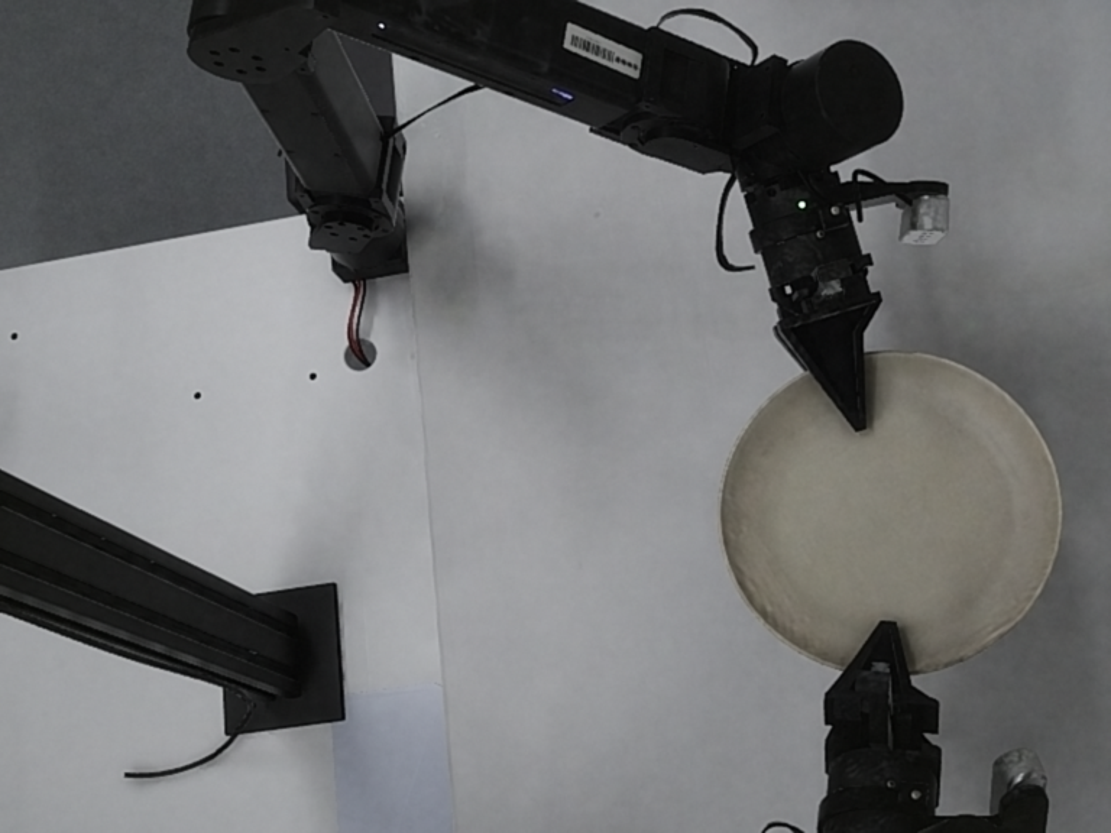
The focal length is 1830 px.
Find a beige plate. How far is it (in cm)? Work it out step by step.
Location: (948, 453)
Endpoints: (717, 498), (1061, 526)
Size in the image = sqrt((1061 - 717)^2 + (526 - 498)^2) = 345 px
Real size ≈ 19.7 cm
Distance from the camera = focal length * real size / size in the image = 1830 * 19.7 / 345 = 104.5 cm
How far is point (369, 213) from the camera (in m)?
1.232
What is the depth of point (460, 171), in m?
1.352
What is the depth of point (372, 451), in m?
1.341
